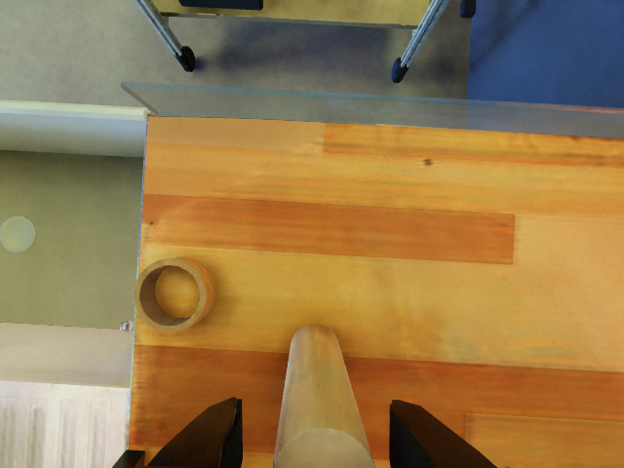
By my estimate, the wooden ring @ [205, 280] is 5.9 in from the camera.
The tall wooden cylinder @ [323, 413] lies at roughly 3.2 in from the camera.
The direct distance between the wooden ring @ [205, 280] and the surface at [14, 93] works out to 38.2 in.
Straight-line distance, the tall wooden cylinder @ [323, 413] to the surface at [144, 311]: 4.6 in.
Along the camera's viewing axis, the surface at [14, 93] is 27.3 in out.
The direct distance between the surface at [275, 75] and the surface at [582, 351] works out to 30.0 in.
